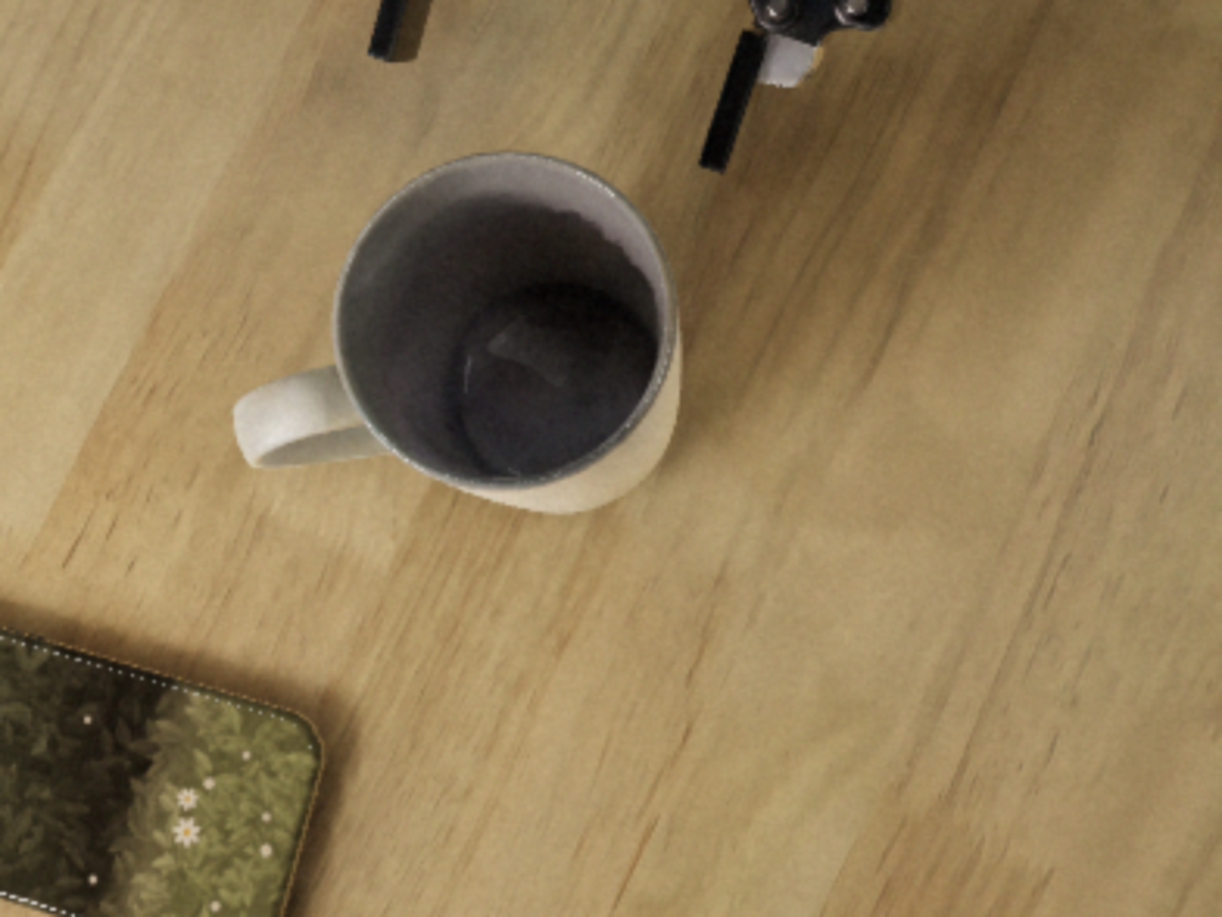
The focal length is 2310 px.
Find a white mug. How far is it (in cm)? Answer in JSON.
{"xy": [534, 285], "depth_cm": 67.5}
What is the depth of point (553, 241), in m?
0.631
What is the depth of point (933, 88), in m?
0.678
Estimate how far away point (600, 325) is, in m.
0.673
